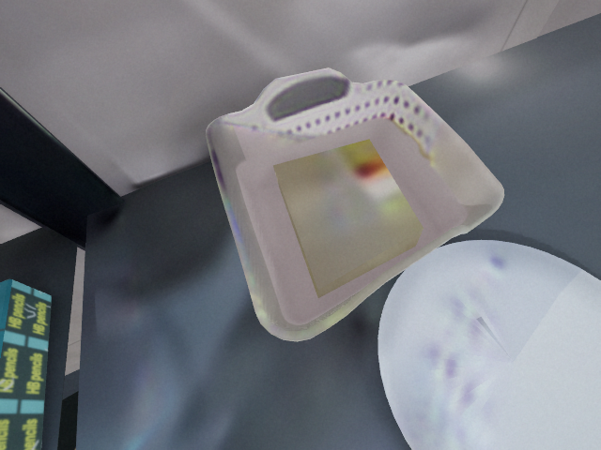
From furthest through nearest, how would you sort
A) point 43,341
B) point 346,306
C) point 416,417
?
1. point 43,341
2. point 416,417
3. point 346,306

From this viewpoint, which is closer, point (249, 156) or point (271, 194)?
point (249, 156)

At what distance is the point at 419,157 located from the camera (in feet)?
0.80

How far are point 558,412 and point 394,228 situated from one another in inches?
5.83

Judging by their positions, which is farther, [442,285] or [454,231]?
[442,285]

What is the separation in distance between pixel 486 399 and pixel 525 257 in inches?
4.46

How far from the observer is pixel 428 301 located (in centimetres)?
19.8

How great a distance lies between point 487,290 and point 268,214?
204mm

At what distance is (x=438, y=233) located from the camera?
0.24m

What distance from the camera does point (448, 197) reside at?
8.73 inches

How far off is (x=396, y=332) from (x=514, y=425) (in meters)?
0.08

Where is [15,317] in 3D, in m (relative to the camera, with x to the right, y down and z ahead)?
(-0.228, 0.074, 0.203)

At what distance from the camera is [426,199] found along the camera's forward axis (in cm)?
24.9

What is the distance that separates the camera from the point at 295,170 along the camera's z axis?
0.819 ft

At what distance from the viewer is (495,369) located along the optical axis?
0.17 m

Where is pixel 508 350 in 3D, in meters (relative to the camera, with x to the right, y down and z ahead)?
(0.144, 0.087, 0.176)

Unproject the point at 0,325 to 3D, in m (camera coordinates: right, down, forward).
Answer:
(-0.226, 0.076, 0.191)

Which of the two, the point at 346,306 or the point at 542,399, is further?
the point at 542,399

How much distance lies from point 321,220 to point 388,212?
2.24 inches

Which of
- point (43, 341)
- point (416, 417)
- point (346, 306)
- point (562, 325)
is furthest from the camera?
point (43, 341)

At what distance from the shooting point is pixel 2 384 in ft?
0.57

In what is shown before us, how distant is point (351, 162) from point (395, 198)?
57 millimetres

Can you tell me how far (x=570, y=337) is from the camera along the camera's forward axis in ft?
0.58
